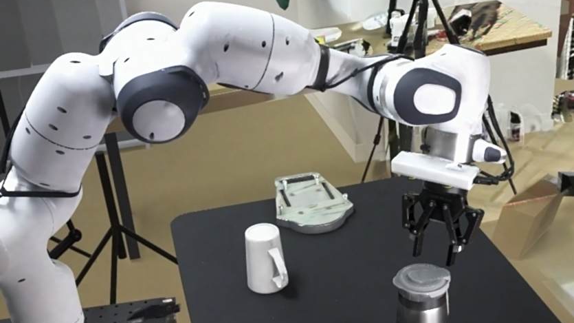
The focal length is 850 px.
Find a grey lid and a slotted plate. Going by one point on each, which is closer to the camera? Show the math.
Grey lid: at (416, 275), depth ≈ 137.8 cm
Slotted plate: at (302, 202), depth ≈ 206.9 cm
Compare the depths: 137.8 < 206.9
Answer: grey lid
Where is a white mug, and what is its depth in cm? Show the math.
Location: (269, 270)
Opposite edges: (264, 223), (268, 293)
Size in the image = √((268 − 264)² + (293 − 223)²) = 70 px
Real size ≈ 14.5 cm
Depth = focal length × real size / size in the image = 850 × 14.5 / 70 = 176.1 cm
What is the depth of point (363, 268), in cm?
184.4
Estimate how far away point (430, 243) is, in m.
1.922
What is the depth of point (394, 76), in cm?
128.3
